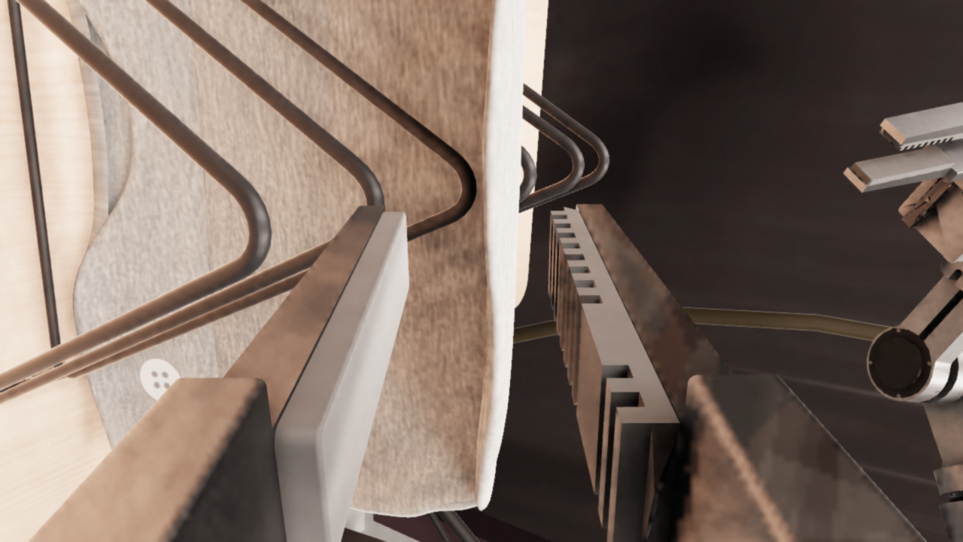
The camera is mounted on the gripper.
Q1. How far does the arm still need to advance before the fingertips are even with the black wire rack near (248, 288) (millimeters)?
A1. 47 mm.

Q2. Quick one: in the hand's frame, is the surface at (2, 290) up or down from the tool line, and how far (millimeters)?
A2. Down 60 mm.

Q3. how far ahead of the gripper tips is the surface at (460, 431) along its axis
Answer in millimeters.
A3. 80 mm.

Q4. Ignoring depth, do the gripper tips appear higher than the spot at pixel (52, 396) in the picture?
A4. Yes.

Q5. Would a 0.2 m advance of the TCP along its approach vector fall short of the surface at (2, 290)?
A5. No.

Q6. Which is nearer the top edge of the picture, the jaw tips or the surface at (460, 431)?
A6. The jaw tips.

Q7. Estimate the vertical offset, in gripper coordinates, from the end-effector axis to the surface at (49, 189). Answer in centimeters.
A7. Down 3 cm.

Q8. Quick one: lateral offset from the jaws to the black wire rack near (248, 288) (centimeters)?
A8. Left 5 cm.

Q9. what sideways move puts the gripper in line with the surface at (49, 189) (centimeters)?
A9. Left 16 cm.

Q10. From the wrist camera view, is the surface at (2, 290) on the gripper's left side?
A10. Yes.

